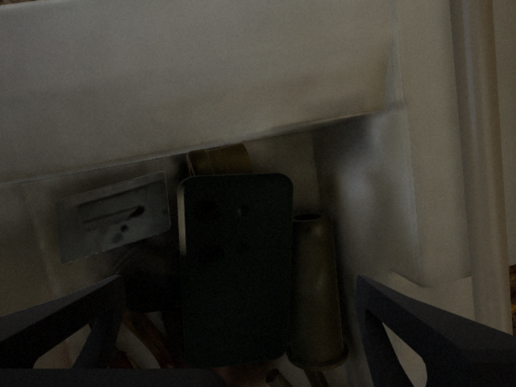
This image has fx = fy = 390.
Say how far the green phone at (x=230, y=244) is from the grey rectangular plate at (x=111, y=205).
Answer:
Estimated: 0.095 metres.
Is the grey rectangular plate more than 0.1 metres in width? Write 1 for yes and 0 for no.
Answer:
0
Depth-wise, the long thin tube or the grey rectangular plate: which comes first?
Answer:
Looks like the long thin tube.
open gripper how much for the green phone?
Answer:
It's about 0.082 metres across.
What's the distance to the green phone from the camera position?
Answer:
Looks like 0.284 metres.
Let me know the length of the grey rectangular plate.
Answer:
I'd put the grey rectangular plate at 0.084 metres.
